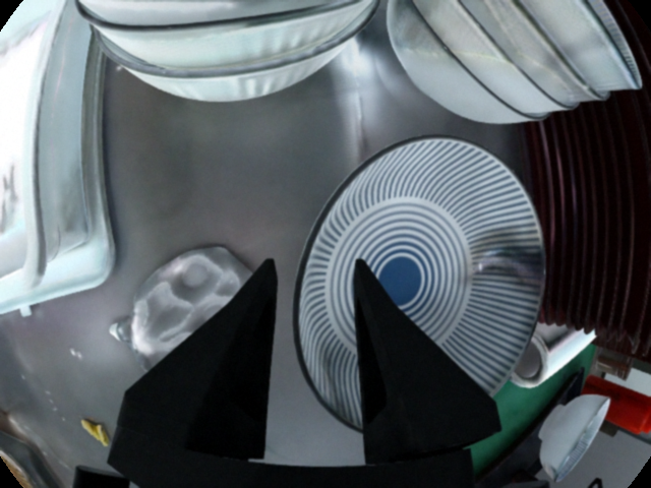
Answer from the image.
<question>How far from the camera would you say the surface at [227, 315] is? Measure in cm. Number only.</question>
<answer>6.8</answer>
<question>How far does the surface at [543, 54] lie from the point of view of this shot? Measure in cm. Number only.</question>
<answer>7.0</answer>
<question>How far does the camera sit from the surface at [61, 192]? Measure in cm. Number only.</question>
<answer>10.2</answer>
